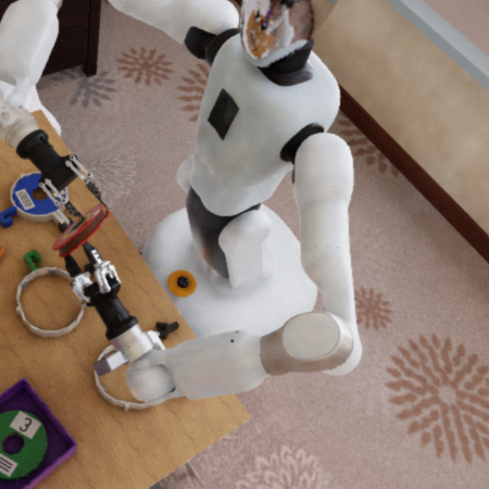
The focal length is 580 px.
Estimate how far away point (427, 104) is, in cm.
248.1
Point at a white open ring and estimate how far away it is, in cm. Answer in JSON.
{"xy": [28, 255], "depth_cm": 133.9}
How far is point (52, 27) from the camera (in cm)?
117.5
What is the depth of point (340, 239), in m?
1.017
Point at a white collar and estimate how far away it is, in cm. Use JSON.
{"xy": [102, 388], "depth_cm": 120.3}
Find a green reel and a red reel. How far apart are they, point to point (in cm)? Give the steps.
Green reel: at (26, 455), depth ≈ 110.1 cm
Red reel: at (78, 239), depth ≈ 104.2 cm
Offset across the image ≈ 42.6 cm
Depth offset = 110.1 − 104.2 = 5.9 cm
Straight-line distance = √(offset across the image² + depth offset²) = √(42.6² + 5.9²) = 43.0 cm
